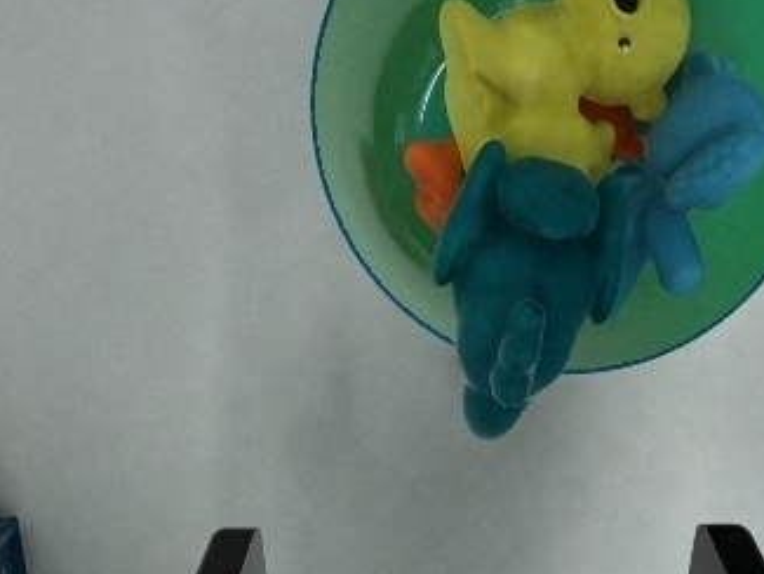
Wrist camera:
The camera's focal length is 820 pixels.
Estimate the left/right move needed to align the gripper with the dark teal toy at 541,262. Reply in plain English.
To line the gripper up with the dark teal toy at 541,262, it needs to move 2.0cm right.
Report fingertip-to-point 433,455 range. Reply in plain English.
Point 433,455 sits 20.8cm from the gripper's fingertips.
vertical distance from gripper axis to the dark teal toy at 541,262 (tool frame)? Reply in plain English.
In the end effector frame, the vertical misalignment between the approach axis and the dark teal toy at 541,262 is 0.9cm up.
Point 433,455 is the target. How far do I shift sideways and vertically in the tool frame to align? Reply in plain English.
The in-plane displacement from the gripper axis to point 433,455 amounts to 1.1cm left and 10.0cm down.
